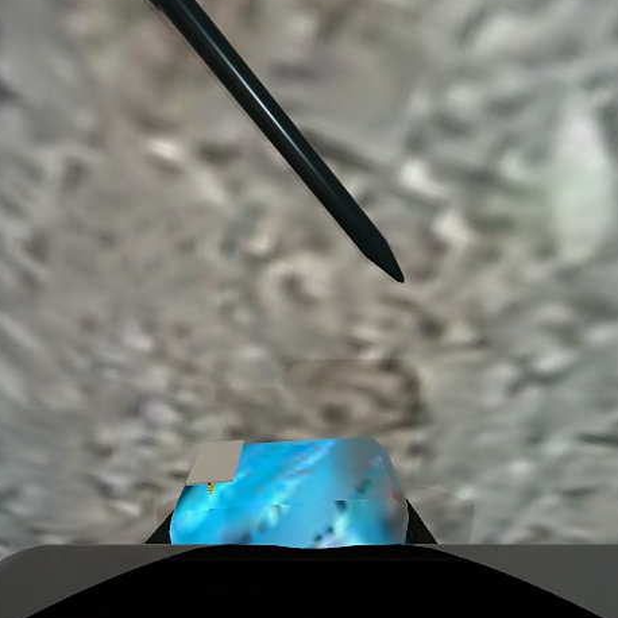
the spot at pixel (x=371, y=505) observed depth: 0.075 m
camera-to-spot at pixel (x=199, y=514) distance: 0.074 m
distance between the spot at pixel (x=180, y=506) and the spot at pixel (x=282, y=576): 0.080 m
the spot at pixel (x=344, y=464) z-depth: 0.085 m
